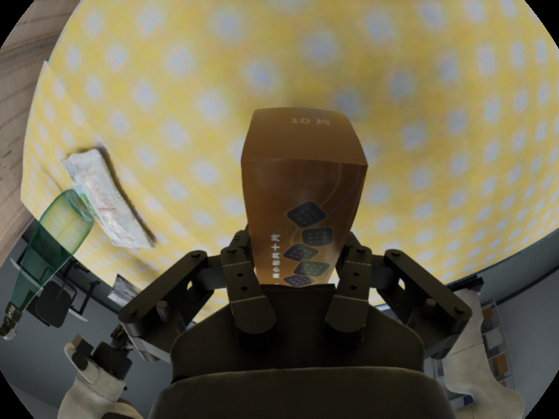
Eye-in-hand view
Tell me the up/down offset of the green spray bottle at 66,235 relative to the end effector's line of sight in the wrist image. (Unit: metres) Round it. Reply in plain English. Answer: Jog 0.05 m down.
Relative to the gripper, is the green spray bottle at 66,235 on the left? Answer yes or no. Answer: Yes.
How far away along the pointing direction is the green spray bottle at 66,235 from the gripper fingertips (metres)? Round it. Reply in plain English. Answer: 0.06 m.
